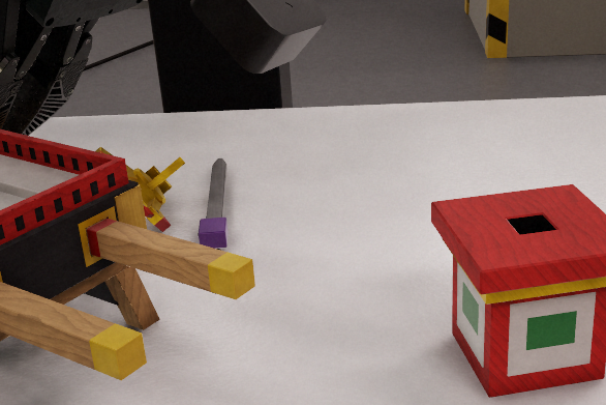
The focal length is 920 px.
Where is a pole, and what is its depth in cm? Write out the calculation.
Location: (73, 341)
Opposite edges: (46, 349), (63, 304)
Size in pixels = √((63 − 46)² + (349 − 304)²) = 48 px
True size ≈ 1.7 cm
Distance from the camera = focal length × true size ÷ size in pixels = 920 × 1.7 ÷ 48 = 32.6 cm
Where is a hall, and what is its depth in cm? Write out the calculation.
Location: (553, 239)
Opposite edges: (530, 189), (562, 385)
Size in pixels = √((562 − 530)² + (385 − 189)²) = 199 px
True size ≈ 9.0 cm
Distance from the camera = focal length × true size ÷ size in pixels = 920 × 9.0 ÷ 199 = 41.6 cm
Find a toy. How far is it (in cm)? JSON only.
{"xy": [213, 220], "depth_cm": 54.6}
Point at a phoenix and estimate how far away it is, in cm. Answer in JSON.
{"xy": [151, 195], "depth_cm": 57.0}
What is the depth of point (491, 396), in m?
0.397
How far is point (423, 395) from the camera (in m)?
0.402
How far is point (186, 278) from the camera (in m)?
0.374
